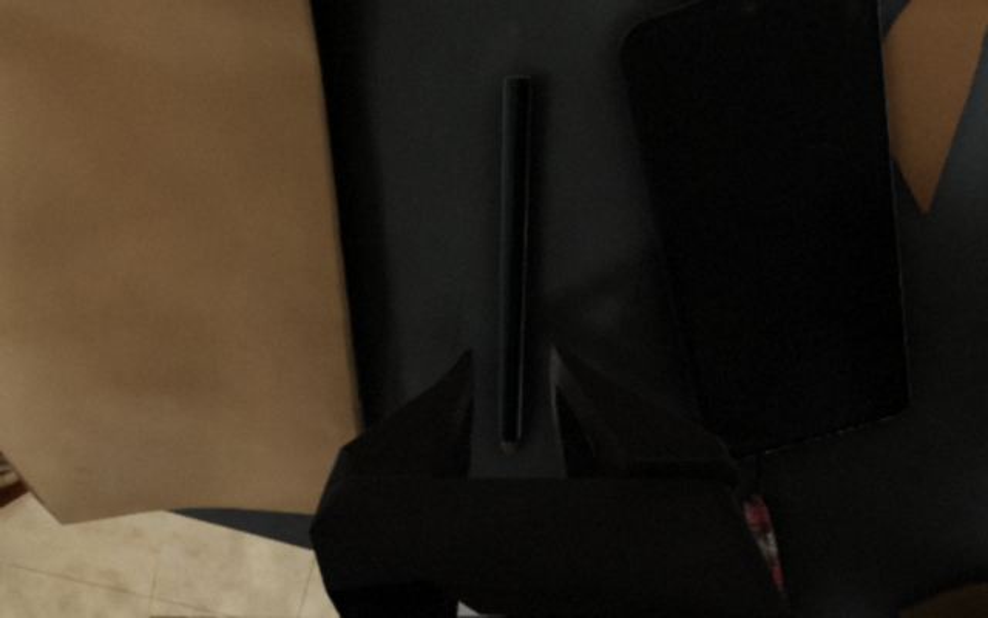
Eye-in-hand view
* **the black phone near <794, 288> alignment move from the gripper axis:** right by 0.102 meters, then up by 0.017 meters
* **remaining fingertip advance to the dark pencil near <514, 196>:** 0.031 meters
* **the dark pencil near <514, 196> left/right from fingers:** right by 0.001 meters
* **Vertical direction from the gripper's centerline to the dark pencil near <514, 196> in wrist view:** up
